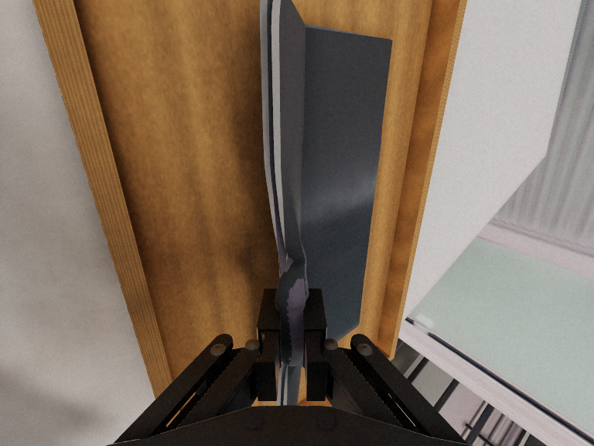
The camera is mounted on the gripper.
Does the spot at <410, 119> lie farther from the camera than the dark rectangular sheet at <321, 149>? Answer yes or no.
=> yes
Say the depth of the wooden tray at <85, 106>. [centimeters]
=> ~7.9 centimeters
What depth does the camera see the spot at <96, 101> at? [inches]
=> ~3.2 inches
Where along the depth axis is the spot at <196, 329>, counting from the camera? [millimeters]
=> ~149 millimeters
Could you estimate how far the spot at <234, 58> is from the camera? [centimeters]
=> ~11.5 centimeters
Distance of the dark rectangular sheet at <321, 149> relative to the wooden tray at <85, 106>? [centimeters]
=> ~10.3 centimeters
